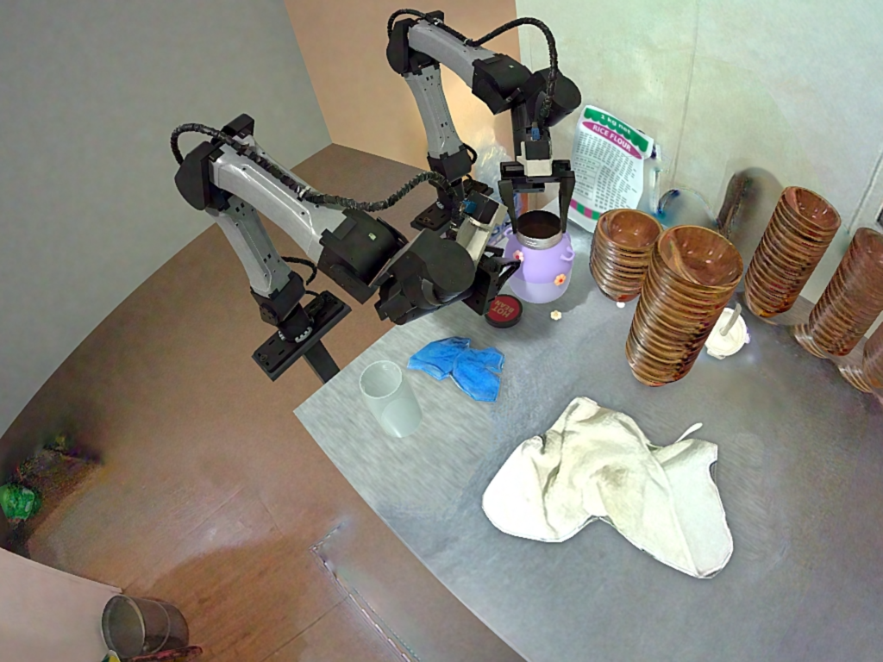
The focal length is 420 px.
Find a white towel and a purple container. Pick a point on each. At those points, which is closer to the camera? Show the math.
White towel: at (619, 485), depth ≈ 49.3 cm
Purple container: at (541, 263), depth ≈ 56.8 cm
Compare the depths: 49.3 < 56.8
Closer to the camera: white towel
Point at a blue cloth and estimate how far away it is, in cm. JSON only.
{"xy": [455, 355], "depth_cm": 68.8}
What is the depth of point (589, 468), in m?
0.52
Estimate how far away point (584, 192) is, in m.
0.80
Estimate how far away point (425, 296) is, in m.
0.40
